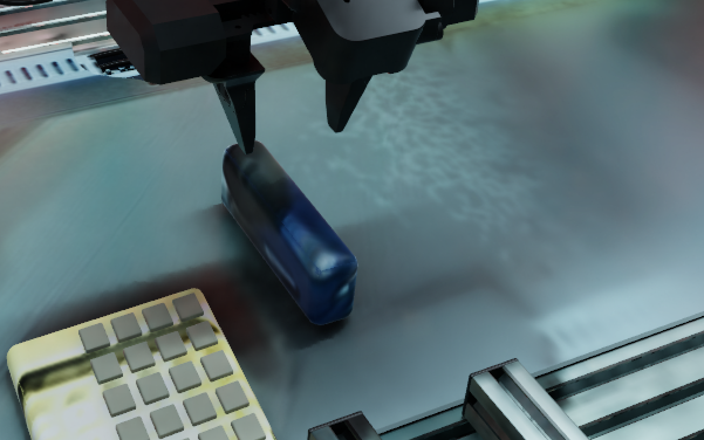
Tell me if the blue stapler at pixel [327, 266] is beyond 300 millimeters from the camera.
yes
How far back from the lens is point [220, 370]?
approximately 662 millimeters
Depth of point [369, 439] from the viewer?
approximately 623 millimeters
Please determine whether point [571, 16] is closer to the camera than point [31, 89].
no
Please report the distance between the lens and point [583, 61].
approximately 979 millimeters
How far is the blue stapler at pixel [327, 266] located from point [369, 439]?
approximately 110 millimeters
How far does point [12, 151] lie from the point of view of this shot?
approximately 827 millimeters
